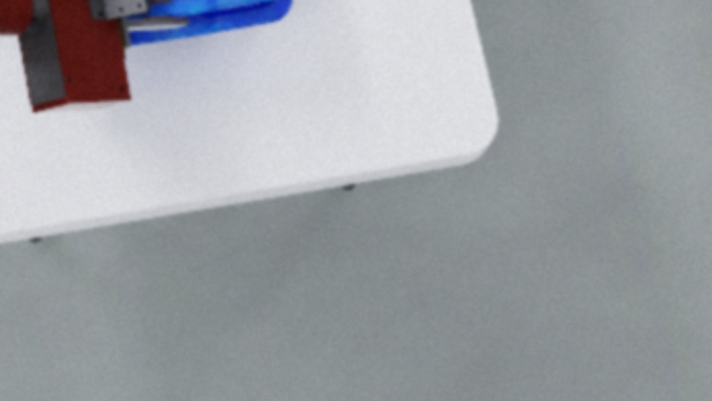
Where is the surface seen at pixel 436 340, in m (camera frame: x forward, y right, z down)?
(2.107, 0.122, 0.212)

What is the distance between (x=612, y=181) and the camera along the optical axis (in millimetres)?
2196

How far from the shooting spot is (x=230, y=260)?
210.4 centimetres

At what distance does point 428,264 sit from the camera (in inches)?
84.01

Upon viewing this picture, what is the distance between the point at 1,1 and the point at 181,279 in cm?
106.5

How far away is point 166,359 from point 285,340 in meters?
0.177

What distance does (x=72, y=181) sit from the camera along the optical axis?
4.341 ft

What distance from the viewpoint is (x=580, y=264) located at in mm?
2158

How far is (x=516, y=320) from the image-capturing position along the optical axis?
2.127 metres

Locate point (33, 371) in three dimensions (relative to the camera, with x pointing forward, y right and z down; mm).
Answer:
(2036, -470, 249)

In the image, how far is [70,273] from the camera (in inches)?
81.72

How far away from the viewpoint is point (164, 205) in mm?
1328

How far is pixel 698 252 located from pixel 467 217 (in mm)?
369

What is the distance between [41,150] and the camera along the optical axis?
1.328 m

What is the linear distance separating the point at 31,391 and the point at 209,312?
28.1 cm

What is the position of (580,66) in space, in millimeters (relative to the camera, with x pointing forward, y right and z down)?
(2238, 359, -215)

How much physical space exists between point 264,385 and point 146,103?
0.807 metres
